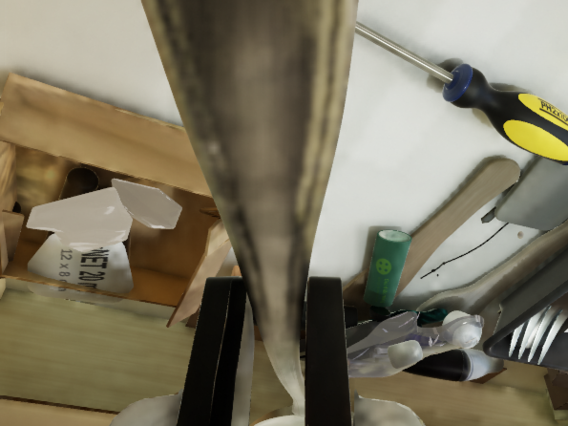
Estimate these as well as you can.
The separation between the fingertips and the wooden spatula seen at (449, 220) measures 29.8 centimeters.
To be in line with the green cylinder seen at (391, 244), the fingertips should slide 7.0 centimeters to the right.
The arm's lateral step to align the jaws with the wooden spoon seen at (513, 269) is 17.6 centimeters to the right.
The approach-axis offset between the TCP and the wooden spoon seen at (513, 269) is 23.6 centimeters.
